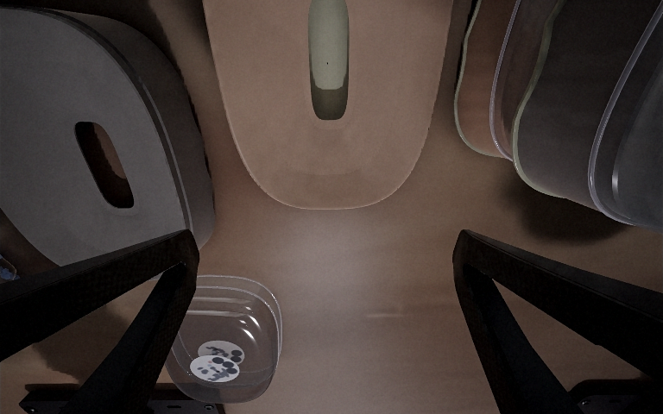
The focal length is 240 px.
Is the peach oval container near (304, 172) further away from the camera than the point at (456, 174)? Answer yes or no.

no

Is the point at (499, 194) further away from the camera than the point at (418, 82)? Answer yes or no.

yes

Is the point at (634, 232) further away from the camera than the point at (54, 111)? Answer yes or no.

yes

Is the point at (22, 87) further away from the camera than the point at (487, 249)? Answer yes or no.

yes

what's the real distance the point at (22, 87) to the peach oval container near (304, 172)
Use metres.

Best guess: 0.129 metres.

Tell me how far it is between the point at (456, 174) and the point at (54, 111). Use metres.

Best guess: 0.219 metres.

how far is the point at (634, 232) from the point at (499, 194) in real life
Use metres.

Around 0.120 metres.

